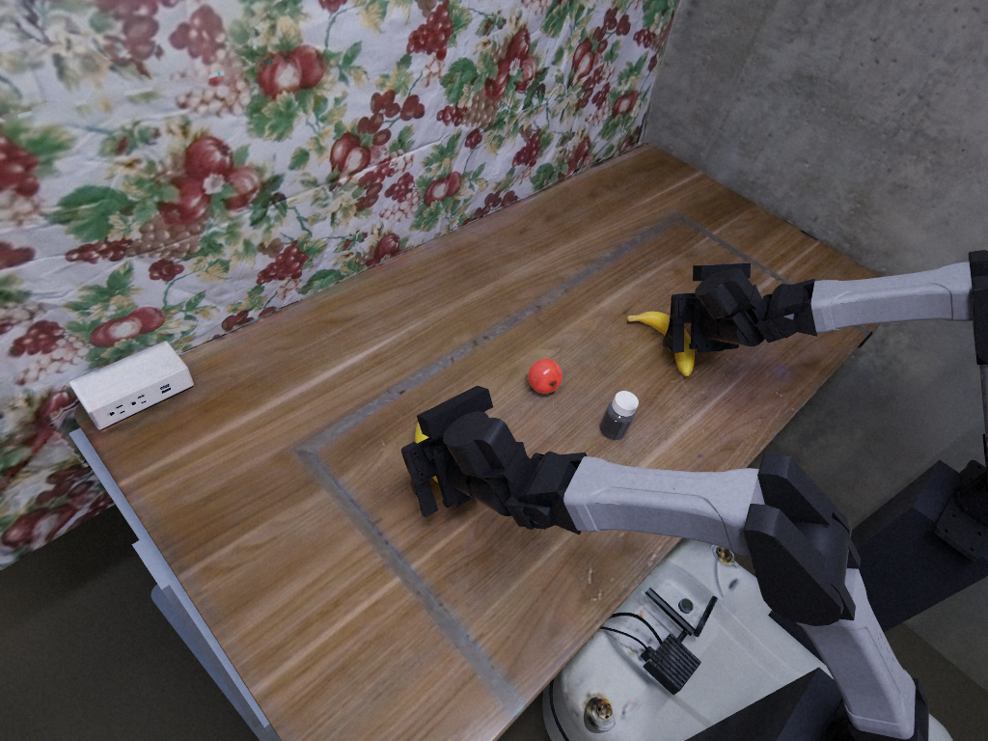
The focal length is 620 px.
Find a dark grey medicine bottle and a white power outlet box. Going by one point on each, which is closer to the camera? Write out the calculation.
Dark grey medicine bottle: pixel (617, 425), depth ≈ 97.3 cm
White power outlet box: pixel (112, 396), depth ≈ 87.2 cm
Comparison: 87.2 < 97.3
Answer: white power outlet box
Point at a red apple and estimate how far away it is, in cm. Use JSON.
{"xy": [543, 379], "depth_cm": 100.8}
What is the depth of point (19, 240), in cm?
69.8
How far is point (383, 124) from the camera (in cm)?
97.6
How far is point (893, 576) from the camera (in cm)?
109.3
